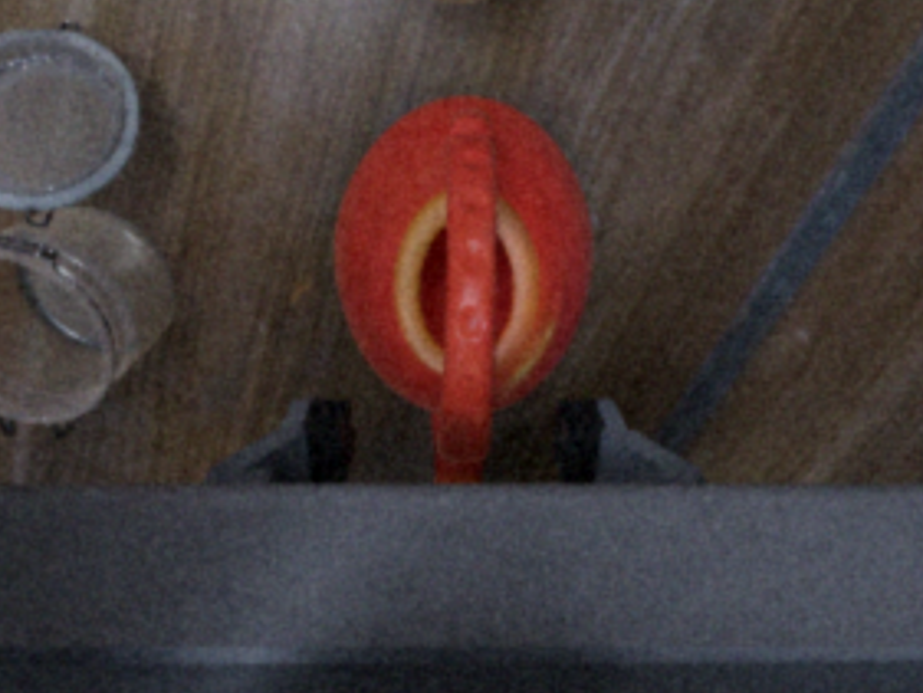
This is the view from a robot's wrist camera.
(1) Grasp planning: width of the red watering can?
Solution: 11.0 cm.
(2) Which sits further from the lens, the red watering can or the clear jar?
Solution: The clear jar.
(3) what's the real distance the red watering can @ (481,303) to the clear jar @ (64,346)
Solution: 26.4 cm.
